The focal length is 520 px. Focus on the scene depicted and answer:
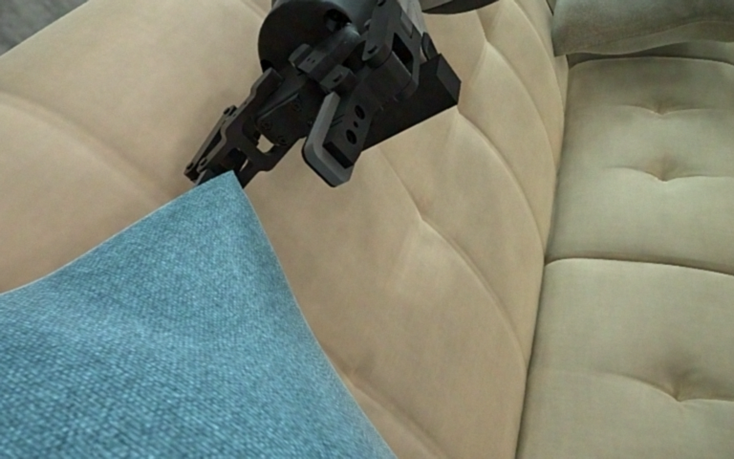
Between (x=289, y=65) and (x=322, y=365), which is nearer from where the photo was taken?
(x=322, y=365)

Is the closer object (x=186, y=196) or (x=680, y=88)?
(x=186, y=196)

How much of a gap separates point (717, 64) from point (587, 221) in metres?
0.549

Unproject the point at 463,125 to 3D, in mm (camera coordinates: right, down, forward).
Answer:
(121, -131, 651)

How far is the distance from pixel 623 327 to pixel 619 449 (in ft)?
0.541

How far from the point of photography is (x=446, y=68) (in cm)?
33.1

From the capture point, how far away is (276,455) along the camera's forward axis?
0.382 feet

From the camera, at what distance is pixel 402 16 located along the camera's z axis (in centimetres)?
24.5

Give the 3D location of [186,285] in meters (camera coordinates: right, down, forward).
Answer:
(-0.062, 0.019, 0.178)

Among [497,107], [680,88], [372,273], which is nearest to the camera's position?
[372,273]

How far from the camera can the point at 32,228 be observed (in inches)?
10.34

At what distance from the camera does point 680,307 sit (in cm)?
66.6

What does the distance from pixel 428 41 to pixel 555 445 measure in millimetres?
465

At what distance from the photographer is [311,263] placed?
0.394 metres

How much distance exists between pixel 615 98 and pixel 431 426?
0.827 meters

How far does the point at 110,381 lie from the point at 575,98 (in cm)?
110.7

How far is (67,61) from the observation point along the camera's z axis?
0.330m

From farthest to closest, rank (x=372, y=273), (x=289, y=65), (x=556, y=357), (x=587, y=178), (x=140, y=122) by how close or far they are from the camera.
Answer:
(x=587, y=178), (x=556, y=357), (x=372, y=273), (x=140, y=122), (x=289, y=65)

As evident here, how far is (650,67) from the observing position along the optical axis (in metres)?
1.070

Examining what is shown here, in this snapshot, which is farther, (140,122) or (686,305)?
(686,305)

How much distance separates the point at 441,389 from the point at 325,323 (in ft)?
0.494

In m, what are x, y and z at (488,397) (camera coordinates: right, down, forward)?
(0.128, 0.176, 0.542)

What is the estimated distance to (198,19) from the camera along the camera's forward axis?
39.2 centimetres
